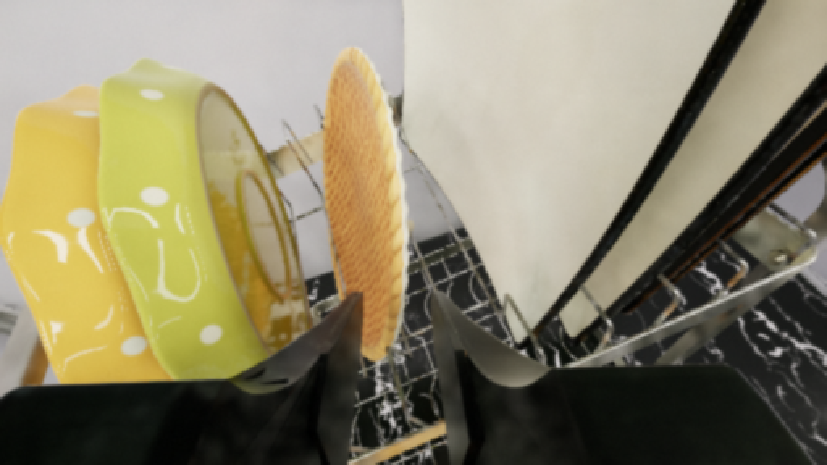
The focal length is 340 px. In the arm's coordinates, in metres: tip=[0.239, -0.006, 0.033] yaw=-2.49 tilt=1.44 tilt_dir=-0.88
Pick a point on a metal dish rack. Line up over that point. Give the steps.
Metal dish rack: at (769, 231)
Spot straight below the gripper: (402, 298)
Offset right in the picture ≈ 0.178 m
Offset up in the picture ≈ 0.031 m
Picture right, in the arm's axes = (cos(yaw), sin(yaw)) = (cos(-2.49), sin(-2.49)) = (-0.795, -0.606)
Picture up, in the arm's axes = (-sin(yaw), cos(yaw)) = (0.606, -0.795)
Move = offset right * picture right + offset up * picture up = 0.178 * (-0.795, -0.606) + 0.031 * (0.606, -0.795) = (-0.123, -0.133) m
New position = tip + move = (0.239, -0.006) + (-0.123, -0.133) = (0.116, -0.139) m
Distance to move = sqrt((-0.123)^2 + (-0.133)^2) = 0.181 m
Lined up before moving (within 0.02 m)? 0.181 >= 0.02, so no
